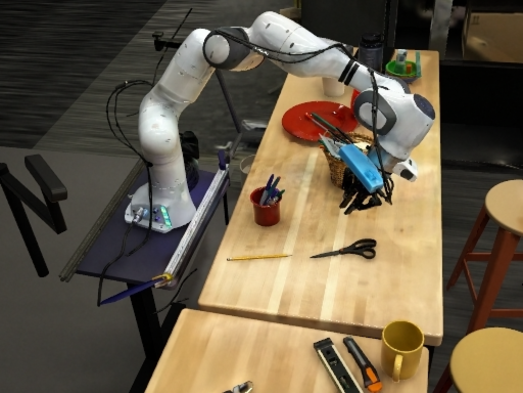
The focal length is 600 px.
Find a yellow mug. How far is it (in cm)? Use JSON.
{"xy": [400, 358], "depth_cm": 122.3}
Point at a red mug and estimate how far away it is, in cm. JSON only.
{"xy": [260, 218], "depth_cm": 168.9}
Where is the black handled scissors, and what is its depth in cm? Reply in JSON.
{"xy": [348, 249], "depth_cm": 160.3}
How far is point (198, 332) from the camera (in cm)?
142.6
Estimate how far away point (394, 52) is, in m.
2.508
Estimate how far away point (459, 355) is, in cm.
170.9
